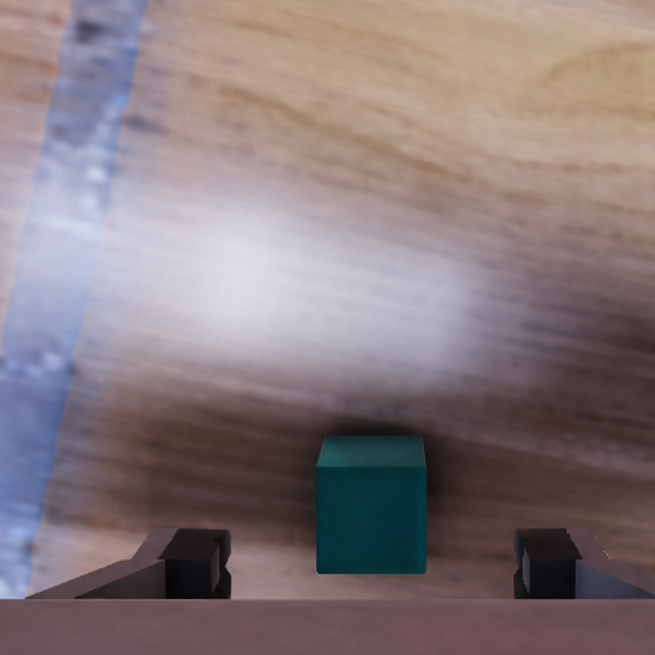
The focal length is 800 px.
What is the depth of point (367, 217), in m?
0.200
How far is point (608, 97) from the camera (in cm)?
19.8
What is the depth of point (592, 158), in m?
0.199
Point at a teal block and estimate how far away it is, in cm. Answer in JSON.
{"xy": [359, 504], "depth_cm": 17.9}
